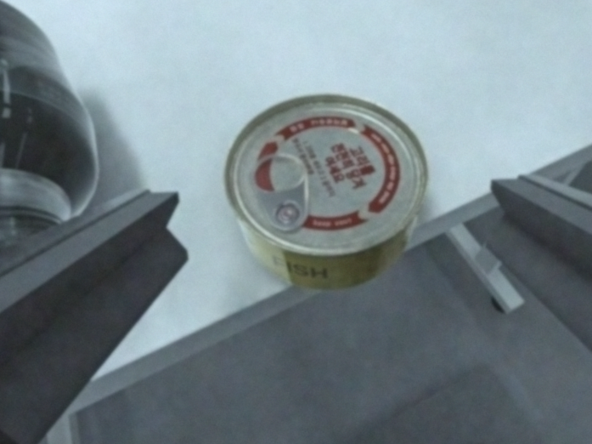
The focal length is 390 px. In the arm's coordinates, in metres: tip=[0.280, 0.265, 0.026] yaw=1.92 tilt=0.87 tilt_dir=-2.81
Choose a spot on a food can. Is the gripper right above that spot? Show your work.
Food can: at (356, 156)
Going straight down, the gripper lands at: (335, 229)
Error right in the picture ≈ 0.010 m
Error up in the picture ≈ 0.033 m
Picture right, in the arm's axes = (cos(yaw), sin(yaw)) = (cos(1.92), sin(1.92)) = (-0.342, 0.940)
Picture up, in the arm's axes = (-sin(yaw), cos(yaw)) = (-0.940, -0.342)
Move = error right × picture right + error up × picture up = 0.010 × (-0.342, 0.940) + 0.033 × (-0.940, -0.342) = (-0.034, -0.002) m
New position = tip + move = (0.280, 0.265) + (-0.034, -0.002) = (0.246, 0.263) m
Length of the move = √((-0.034)² + (-0.002)²) = 0.034 m
Lined up (within 0.02 m)? 0.034 ≥ 0.02, so no
